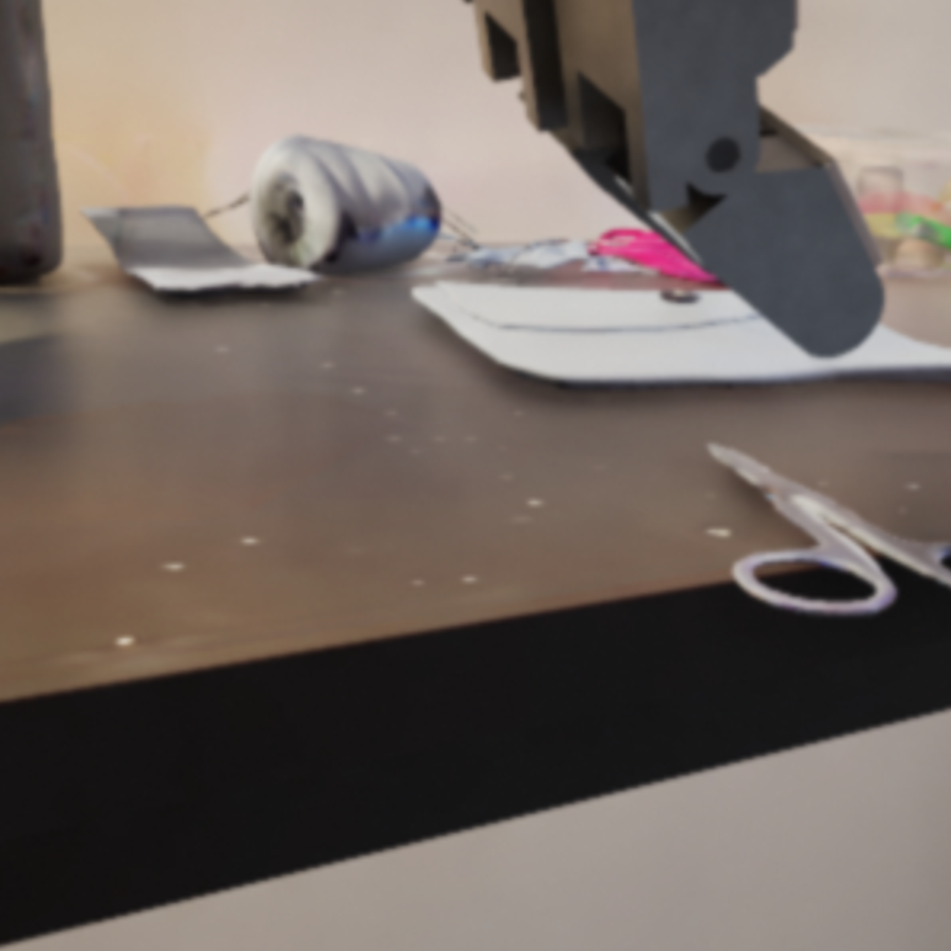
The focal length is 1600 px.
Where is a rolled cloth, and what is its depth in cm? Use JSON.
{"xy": [355, 209], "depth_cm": 52.4}
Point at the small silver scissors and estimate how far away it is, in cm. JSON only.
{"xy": [802, 502], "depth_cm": 29.1}
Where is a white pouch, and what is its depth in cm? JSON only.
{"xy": [643, 343], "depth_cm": 43.5}
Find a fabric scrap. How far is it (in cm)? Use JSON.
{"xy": [183, 263], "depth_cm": 50.1}
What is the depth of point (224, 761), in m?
0.209
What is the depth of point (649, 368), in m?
0.393
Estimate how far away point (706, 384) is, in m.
0.395
